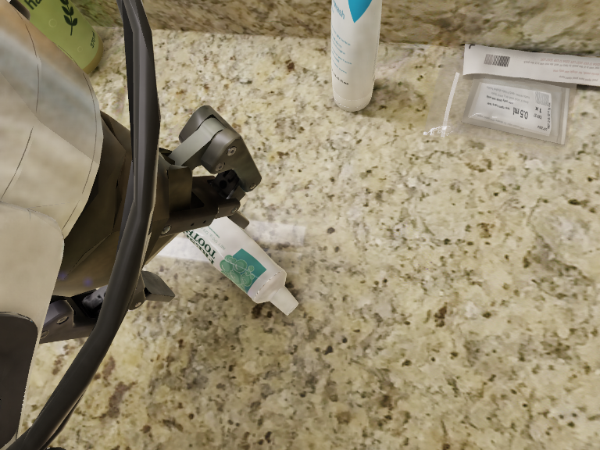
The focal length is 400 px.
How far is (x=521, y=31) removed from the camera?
0.35 m

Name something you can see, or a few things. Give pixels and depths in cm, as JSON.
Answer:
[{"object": "clear flat plastic packet", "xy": [520, 121], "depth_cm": 35.1}, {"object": "long white sachet", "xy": [526, 66], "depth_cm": 36.2}]

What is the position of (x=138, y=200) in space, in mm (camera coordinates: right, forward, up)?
(-31, 77, 5)

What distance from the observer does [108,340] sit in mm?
75

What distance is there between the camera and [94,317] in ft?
0.76

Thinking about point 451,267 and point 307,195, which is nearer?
point 451,267

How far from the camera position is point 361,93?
13.61 inches

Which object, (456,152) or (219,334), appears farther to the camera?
(456,152)

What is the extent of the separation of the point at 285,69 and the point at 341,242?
0.602 feet

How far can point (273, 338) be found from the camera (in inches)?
12.93

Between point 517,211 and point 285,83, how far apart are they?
0.24 m

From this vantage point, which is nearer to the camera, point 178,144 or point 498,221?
point 498,221

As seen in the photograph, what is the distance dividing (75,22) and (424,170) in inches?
13.90

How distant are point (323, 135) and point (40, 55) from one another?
0.29 meters

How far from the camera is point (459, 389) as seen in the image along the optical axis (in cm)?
30.6

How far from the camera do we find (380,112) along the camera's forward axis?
373mm

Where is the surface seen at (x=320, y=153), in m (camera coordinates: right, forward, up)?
(0.019, 0.367, 0.066)

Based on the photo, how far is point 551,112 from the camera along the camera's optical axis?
351 millimetres
